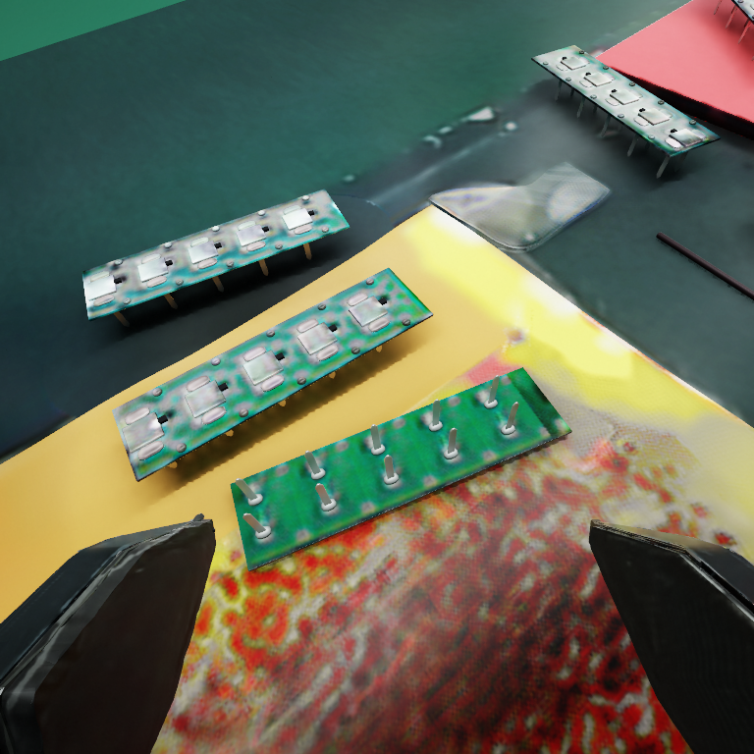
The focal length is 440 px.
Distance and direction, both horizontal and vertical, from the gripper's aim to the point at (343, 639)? Approximately 1.8 centimetres to the left and 7.9 centimetres down.
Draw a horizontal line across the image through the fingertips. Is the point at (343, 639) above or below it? The point at (343, 639) appears below the fingertips in the image.
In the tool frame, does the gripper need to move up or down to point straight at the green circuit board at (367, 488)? For pointing at the green circuit board at (367, 488), the required vertical shift in the gripper frame is down.
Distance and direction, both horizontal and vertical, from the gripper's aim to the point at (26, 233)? Approximately 26.0 centimetres to the left and 8.7 centimetres up.
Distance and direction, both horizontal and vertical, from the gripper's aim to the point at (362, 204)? Approximately 1.5 centimetres to the left and 10.6 centimetres up.
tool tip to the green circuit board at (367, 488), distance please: The gap is 10.1 centimetres.
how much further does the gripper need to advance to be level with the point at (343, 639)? About 5.4 centimetres along the axis.
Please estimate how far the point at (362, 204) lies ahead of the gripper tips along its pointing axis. Something like 24.7 centimetres.
